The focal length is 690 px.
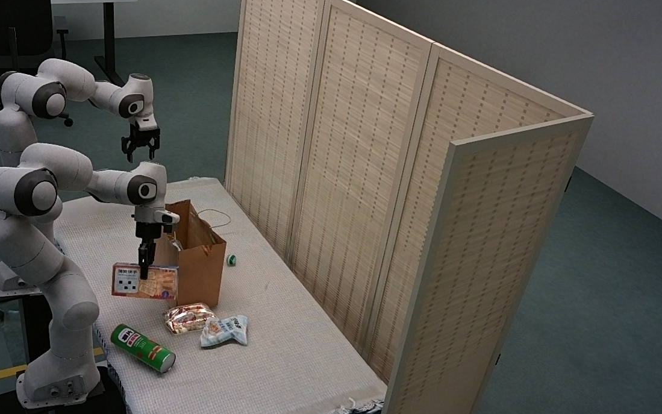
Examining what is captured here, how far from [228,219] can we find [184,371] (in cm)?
84.8

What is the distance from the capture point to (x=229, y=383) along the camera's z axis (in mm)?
2071

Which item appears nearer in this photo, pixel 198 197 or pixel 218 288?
pixel 218 288

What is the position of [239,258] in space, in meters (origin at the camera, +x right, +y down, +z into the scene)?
(-0.347, 0.194, 2.595)

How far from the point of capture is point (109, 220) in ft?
8.775

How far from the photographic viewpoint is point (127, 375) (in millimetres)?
2041

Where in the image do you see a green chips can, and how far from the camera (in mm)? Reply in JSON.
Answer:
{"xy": [152, 355], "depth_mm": 2046}

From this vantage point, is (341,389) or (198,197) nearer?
(341,389)

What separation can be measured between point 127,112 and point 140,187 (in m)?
0.516

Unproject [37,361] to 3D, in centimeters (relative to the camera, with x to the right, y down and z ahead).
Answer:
(-82.4, 43.2, 192.5)

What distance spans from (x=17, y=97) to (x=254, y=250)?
3.358 ft

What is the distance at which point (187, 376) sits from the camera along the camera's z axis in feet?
6.792

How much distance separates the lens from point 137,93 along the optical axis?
7.817 ft

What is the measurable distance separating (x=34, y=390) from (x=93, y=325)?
38.6cm

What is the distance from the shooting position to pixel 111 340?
83.03 inches

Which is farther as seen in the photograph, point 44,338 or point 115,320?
point 44,338

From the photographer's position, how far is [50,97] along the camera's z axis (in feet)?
6.462

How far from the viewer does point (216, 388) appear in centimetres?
204.6
